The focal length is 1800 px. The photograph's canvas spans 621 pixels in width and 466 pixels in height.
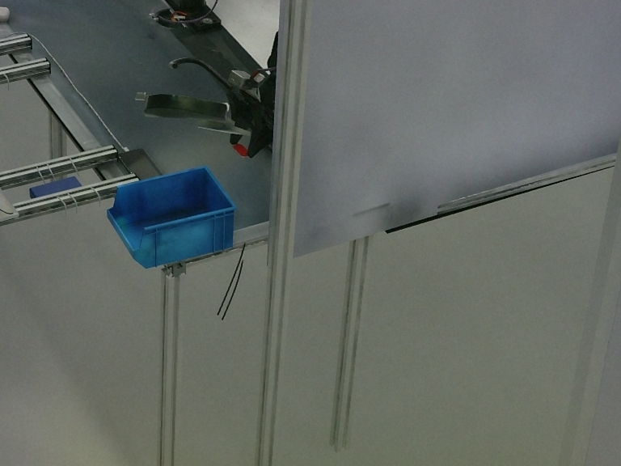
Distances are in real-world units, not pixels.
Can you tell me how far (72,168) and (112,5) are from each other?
2.440ft

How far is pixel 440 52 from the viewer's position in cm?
384.8

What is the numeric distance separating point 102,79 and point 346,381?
0.939 m

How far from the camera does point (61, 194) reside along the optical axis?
155.33 inches

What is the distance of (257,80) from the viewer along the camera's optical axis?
3.736 meters

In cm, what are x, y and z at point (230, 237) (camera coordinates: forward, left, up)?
(385.9, 17.2, -1.0)

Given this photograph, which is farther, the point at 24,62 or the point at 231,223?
the point at 24,62

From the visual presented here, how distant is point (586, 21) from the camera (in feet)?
13.192

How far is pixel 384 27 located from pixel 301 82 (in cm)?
23.1

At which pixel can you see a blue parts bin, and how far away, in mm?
(138,209), 3906 mm

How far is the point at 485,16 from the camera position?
3.854 meters

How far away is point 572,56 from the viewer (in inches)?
159.96

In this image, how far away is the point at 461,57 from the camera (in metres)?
3.886

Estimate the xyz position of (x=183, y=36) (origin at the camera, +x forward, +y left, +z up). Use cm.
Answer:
(455.3, 31.9, 49.5)

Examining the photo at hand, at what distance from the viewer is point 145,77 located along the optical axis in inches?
173.03

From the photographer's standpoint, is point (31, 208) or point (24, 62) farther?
point (24, 62)

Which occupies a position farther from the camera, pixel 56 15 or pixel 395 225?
pixel 56 15

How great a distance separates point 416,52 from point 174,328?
803 millimetres
